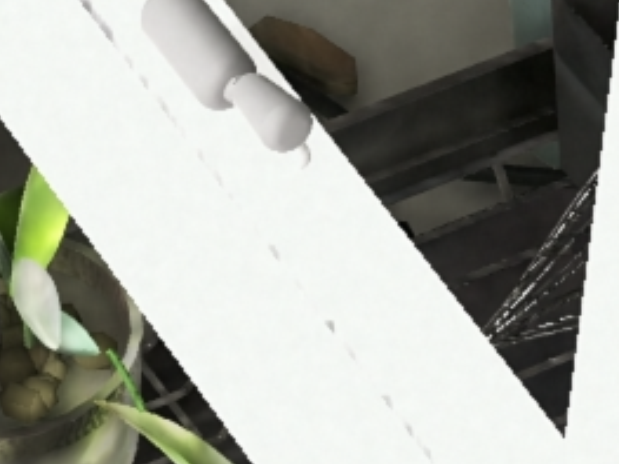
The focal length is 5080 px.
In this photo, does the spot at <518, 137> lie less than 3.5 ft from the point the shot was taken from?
Nope
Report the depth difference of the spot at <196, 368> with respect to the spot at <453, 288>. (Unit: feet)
-3.1
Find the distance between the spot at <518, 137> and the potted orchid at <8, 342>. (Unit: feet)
1.8
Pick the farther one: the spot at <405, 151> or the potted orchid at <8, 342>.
spot at <405, 151>
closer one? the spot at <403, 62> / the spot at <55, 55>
spot at <55, 55>
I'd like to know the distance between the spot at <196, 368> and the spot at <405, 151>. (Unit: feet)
3.1
